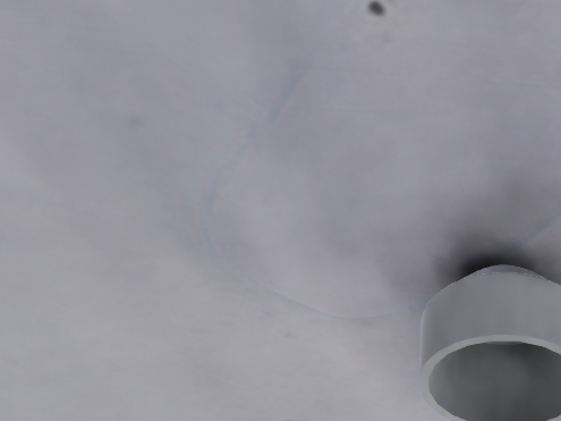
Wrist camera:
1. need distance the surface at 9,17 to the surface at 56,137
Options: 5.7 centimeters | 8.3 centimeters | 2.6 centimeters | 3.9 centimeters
2.6 centimeters
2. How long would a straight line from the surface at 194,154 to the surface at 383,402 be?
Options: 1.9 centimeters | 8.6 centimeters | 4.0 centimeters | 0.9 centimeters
8.6 centimeters
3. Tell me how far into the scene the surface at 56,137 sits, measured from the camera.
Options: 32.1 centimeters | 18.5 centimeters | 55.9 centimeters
18.5 centimeters
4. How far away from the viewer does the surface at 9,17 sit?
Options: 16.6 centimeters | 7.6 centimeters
16.6 centimeters
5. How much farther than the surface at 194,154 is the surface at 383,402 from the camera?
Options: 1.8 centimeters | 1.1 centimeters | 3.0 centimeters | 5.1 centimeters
5.1 centimeters
